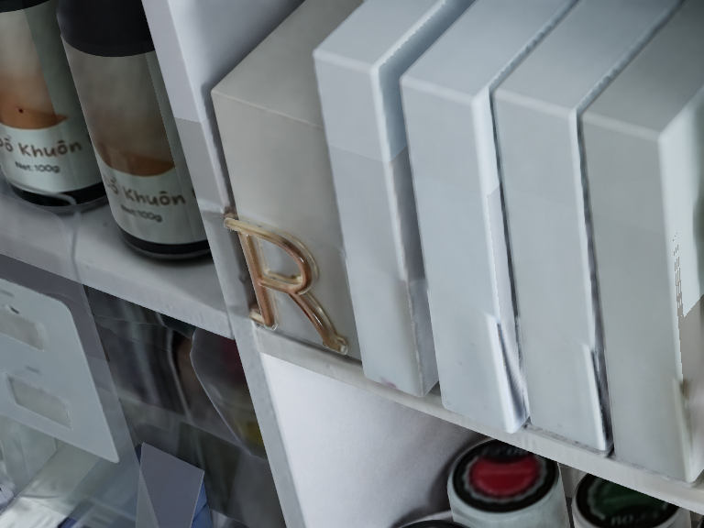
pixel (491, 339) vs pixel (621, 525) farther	Pixel (621, 525).
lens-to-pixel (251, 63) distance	23.6 inches.
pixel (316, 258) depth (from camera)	24.0 inches.
